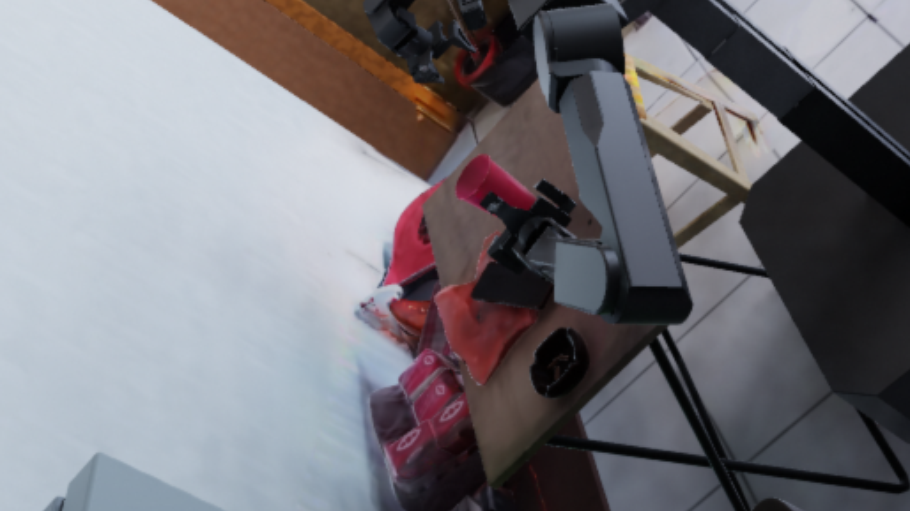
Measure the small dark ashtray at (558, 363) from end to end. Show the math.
Physical size ≈ 10.5 cm
Edges: (534, 388), (584, 339)
Apparent size = √((584 - 534)² + (388 - 339)²) = 70 px
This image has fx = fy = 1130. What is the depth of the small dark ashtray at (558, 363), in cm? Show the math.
Depth = focal length × physical size / apparent size = 1130 × 10.5 / 70 = 169.5 cm
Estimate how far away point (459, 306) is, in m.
1.985
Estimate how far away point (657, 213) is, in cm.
135.4
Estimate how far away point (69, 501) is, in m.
0.882
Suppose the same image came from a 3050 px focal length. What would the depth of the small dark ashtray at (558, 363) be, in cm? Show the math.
Depth = focal length × physical size / apparent size = 3050 × 10.5 / 70 = 457.5 cm
